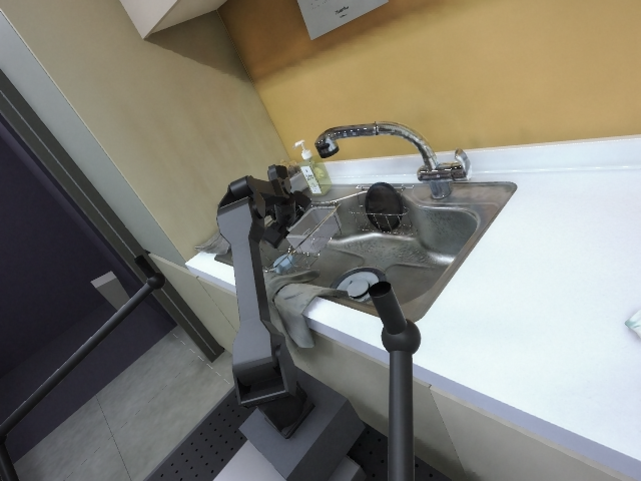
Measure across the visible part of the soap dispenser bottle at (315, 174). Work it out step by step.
Actual span ≈ 20.5 cm
Endpoints: (300, 140), (324, 194)
Apparent span = √((324 − 300)² + (194 − 140)²) = 59 px
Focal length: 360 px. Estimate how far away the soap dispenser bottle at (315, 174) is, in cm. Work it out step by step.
Depth = focal length × actual span / apparent span = 360 × 20.5 / 59 = 125.1 cm
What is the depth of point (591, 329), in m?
0.50
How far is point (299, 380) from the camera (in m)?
0.64
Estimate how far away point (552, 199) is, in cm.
75.8
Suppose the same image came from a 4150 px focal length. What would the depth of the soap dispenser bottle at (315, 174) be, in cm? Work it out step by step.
Depth = focal length × actual span / apparent span = 4150 × 20.5 / 59 = 1441.9 cm
